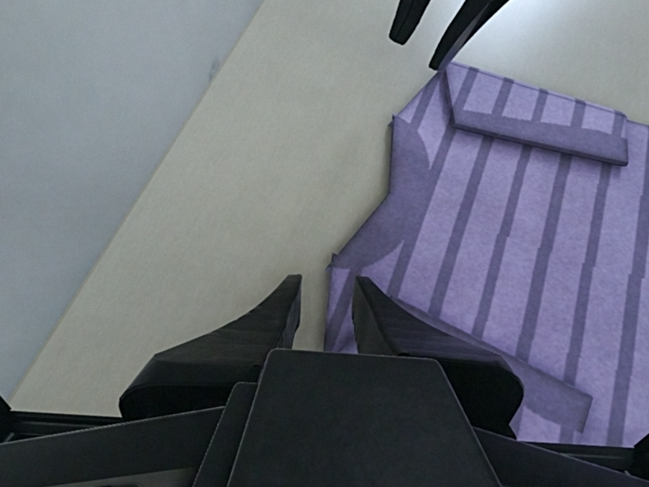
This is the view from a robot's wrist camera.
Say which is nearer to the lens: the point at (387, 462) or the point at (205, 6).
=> the point at (387, 462)
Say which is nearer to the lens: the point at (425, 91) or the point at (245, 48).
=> the point at (425, 91)
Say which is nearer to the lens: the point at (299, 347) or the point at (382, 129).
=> the point at (299, 347)
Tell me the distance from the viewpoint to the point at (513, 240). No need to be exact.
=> 15 cm
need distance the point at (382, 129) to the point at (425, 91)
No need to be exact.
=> 4 cm
